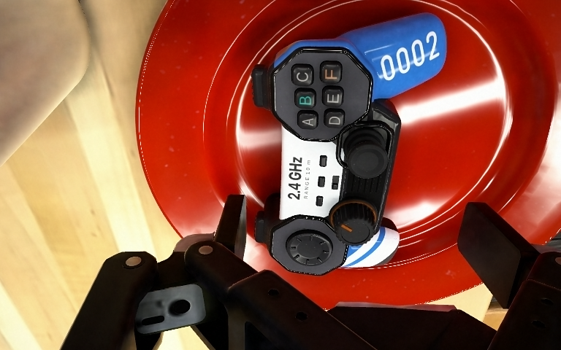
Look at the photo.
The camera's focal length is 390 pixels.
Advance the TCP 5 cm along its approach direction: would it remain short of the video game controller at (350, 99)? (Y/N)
N
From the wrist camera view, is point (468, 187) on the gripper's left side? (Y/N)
N
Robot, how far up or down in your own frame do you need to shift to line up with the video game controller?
Estimate: 3.9 cm up.
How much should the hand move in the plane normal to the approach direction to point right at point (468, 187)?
Go 9.0 cm to the right and 2.9 cm down.
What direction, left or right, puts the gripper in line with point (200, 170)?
I'd say left.
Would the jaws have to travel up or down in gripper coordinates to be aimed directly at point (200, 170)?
The gripper should go down.
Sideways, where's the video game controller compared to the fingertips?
Estimate: 0.2 cm to the right.
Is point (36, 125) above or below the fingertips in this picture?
In the picture, point (36, 125) is above the fingertips.
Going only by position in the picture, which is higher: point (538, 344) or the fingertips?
The fingertips are higher in the picture.
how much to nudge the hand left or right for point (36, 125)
It comes to 13.3 cm to the left.
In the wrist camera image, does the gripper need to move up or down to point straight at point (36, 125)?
Up.
